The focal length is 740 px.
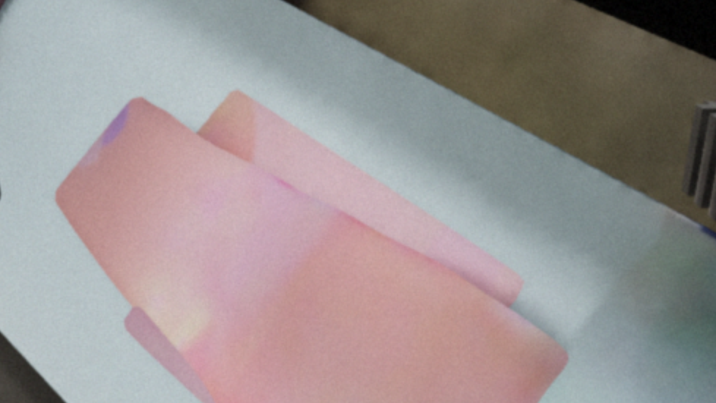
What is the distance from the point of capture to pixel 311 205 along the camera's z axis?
0.47 metres

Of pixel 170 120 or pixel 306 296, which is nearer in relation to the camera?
pixel 306 296

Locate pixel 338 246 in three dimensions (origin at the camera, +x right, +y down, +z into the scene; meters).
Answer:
(-0.012, 0.028, 0.451)

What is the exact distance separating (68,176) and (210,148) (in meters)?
0.13

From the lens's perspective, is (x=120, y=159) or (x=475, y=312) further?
(x=120, y=159)

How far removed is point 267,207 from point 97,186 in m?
0.15

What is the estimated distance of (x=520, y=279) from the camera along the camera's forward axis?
41.0cm

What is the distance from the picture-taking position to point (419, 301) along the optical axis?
423 mm

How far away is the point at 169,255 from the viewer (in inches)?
19.83

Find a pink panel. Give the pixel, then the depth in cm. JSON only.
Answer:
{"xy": [245, 132], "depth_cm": 50.7}

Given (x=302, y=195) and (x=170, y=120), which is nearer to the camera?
(x=302, y=195)

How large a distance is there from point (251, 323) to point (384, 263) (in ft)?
0.32

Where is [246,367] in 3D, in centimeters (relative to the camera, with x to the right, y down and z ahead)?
(-6.9, 10.2, 45.9)

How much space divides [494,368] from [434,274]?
62 mm

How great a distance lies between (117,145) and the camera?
0.55m

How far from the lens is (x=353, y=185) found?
46.4 cm

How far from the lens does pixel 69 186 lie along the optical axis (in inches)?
21.90

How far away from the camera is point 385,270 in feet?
1.43
